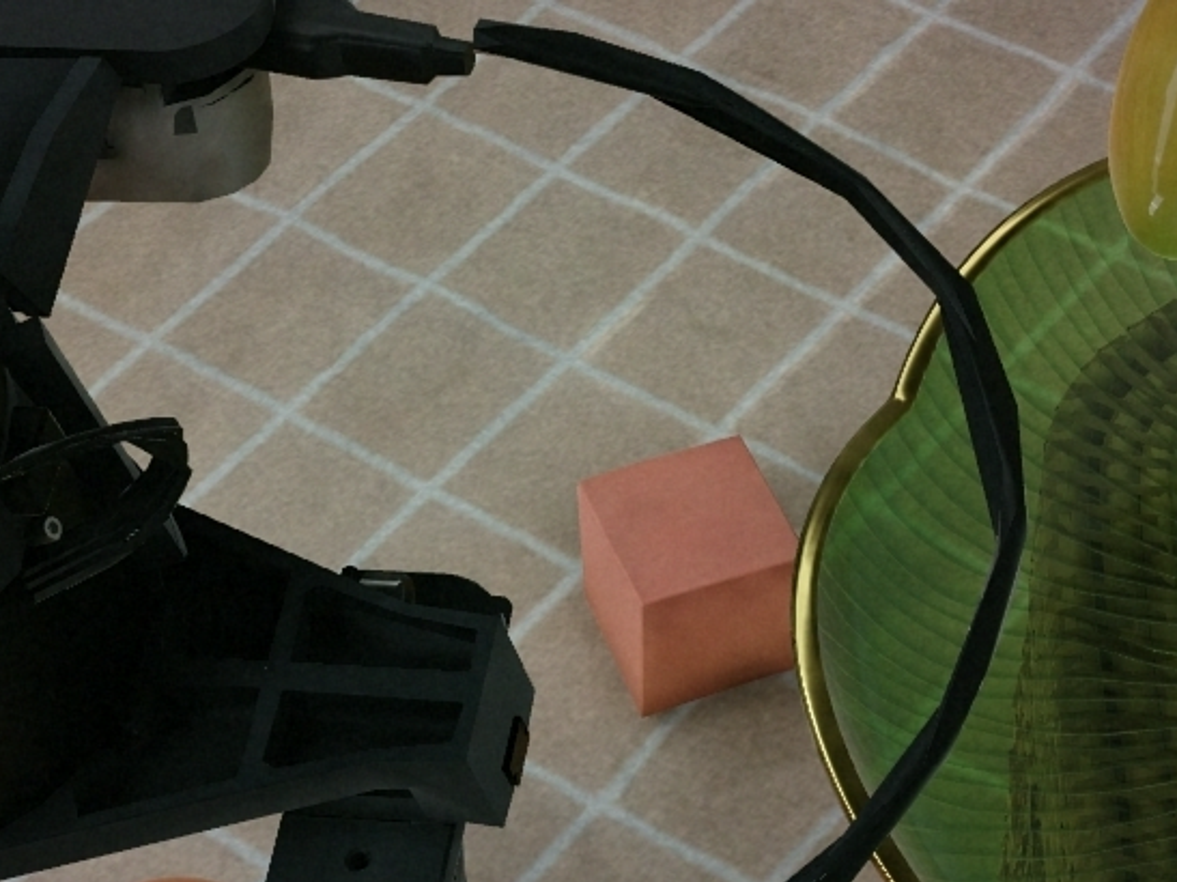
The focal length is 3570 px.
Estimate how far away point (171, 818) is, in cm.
42.3
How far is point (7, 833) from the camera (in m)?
0.42
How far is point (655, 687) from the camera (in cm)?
69.0
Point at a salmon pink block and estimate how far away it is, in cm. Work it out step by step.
Pixel: (661, 538)
Endpoints: (656, 458), (730, 688)
Apparent size = √((730 - 656)² + (688 - 458)²) = 242 px
Real size ≈ 4.7 cm
Depth = focal length · real size / apparent size = 3570 · 4.7 / 242 = 69.3 cm
